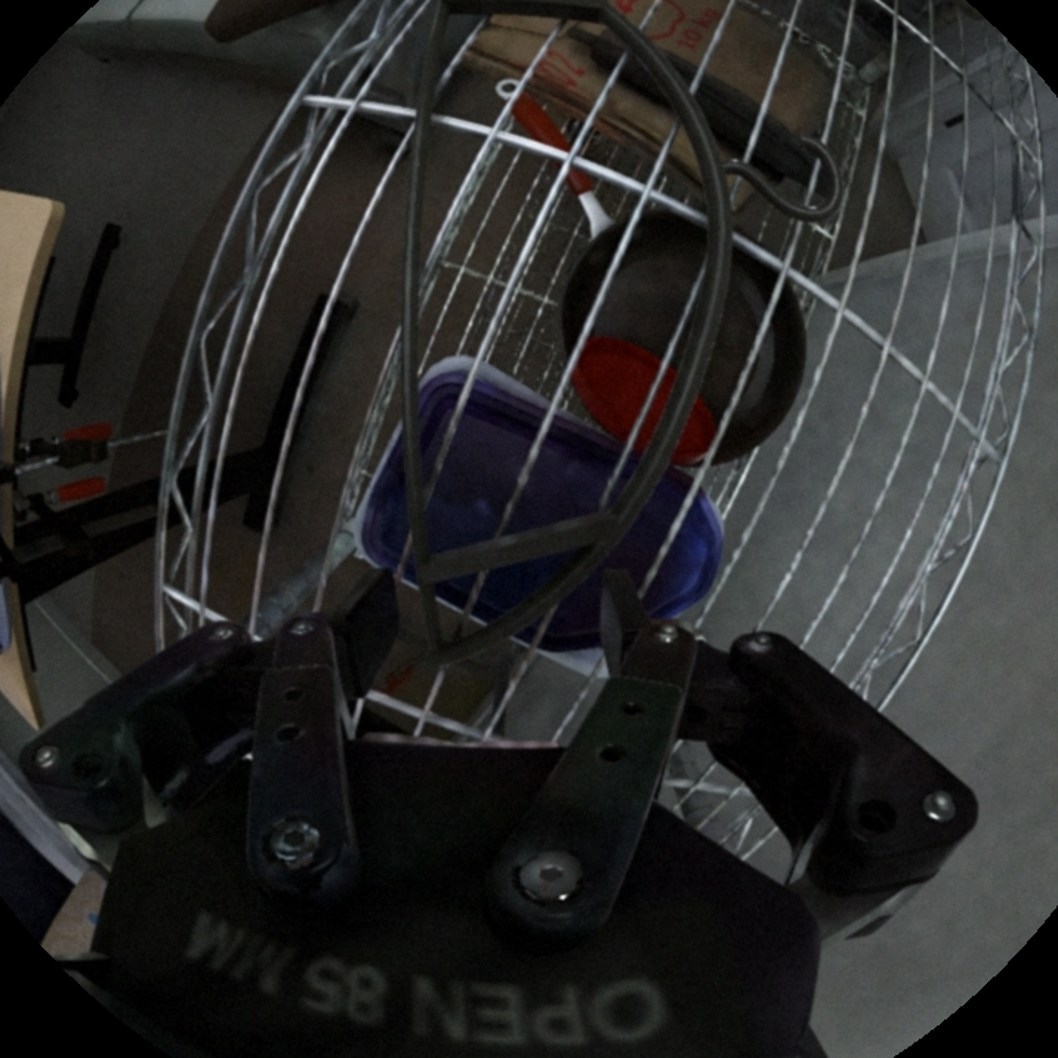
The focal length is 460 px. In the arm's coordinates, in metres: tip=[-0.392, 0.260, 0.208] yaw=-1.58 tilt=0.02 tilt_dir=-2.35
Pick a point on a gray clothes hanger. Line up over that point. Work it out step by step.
Gray clothes hanger: pixel (570, 536)
Going straight down, the gripper lands at: (514, 470)
Offset right in the image ≈ 0.023 m
Offset up in the image ≈ 0.012 m, ignoring height (the point only appears below the landing spot because of the viewpoint)
Image right, in the arm's axes = (cos(yaw), sin(yaw)) = (cos(-1.58), sin(-1.58)) = (-0.009, -1.000)
Image up, in the arm's axes = (-sin(yaw), cos(yaw)) = (1.000, -0.009)
Move = offset right · image right + offset up · image up = 0.023 · (-0.009, -1.000) + 0.012 · (1.000, -0.009) = (0.012, -0.023) m
New position = tip + move = (-0.392, 0.260) + (0.012, -0.023) = (-0.380, 0.237) m
Length of the move = √(0.012² + (-0.023)²) = 0.026 m
Already lined up (within 0.02 m)? 0.026 ≥ 0.02, so no
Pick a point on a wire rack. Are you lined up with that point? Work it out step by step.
Wire rack: pixel (924, 379)
Going straight down, the gripper lands at: (514, 470)
Offset right in the image ≈ 0.188 m
Offset up in the image ≈ 0.078 m
Image right, in the arm's axes = (cos(yaw), sin(yaw)) = (cos(-1.58), sin(-1.58)) = (-0.009, -1.000)
Image up, in the arm's axes = (-sin(yaw), cos(yaw)) = (1.000, -0.009)
Move = offset right · image right + offset up · image up = 0.188 · (-0.009, -1.000) + 0.078 · (1.000, -0.009) = (0.076, -0.189) m
New position = tip + move = (-0.392, 0.260) + (0.076, -0.189) = (-0.316, 0.071) m
Length of the move = √(0.076² + (-0.189)²) = 0.204 m
Lined up (within 0.02 m)? 0.204 ≥ 0.02, so no
